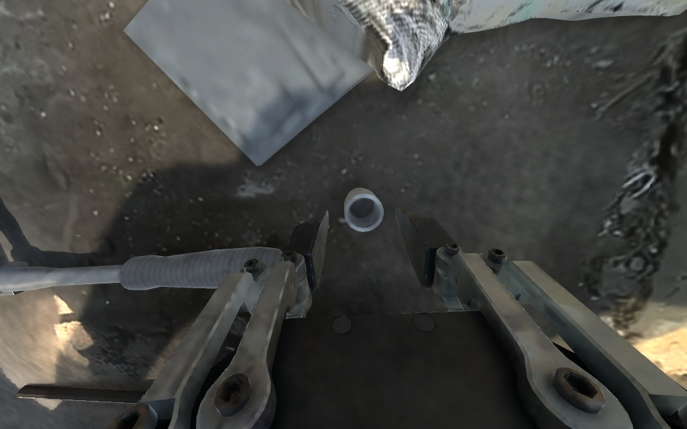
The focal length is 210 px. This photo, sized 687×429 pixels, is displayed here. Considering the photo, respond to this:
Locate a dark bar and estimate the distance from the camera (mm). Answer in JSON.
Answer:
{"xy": [86, 395], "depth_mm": 224}

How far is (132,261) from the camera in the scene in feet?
0.554

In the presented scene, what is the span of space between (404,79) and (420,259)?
0.365 feet

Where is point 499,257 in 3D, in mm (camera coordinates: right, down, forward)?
(50, 14, 66)

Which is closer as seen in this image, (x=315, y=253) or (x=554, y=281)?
(x=554, y=281)

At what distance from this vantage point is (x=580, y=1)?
0.417ft

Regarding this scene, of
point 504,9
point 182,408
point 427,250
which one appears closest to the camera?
point 182,408

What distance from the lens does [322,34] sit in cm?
14.0

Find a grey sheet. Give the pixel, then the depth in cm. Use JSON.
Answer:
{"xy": [295, 73], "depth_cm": 14.7}

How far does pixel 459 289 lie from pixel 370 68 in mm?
151

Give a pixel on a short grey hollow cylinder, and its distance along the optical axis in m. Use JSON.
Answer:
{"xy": [366, 218], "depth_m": 0.159}

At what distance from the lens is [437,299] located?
79 mm

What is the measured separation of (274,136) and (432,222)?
0.423 feet

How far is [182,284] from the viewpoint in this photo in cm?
16.5

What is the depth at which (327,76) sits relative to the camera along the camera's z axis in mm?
147

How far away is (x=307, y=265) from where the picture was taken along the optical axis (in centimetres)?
8.5

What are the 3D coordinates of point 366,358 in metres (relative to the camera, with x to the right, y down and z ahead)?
(0.005, 0.030, 0.043)

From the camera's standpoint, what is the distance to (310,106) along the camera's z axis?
0.152 meters

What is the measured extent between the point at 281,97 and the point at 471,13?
0.135m

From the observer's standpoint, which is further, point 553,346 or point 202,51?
point 202,51
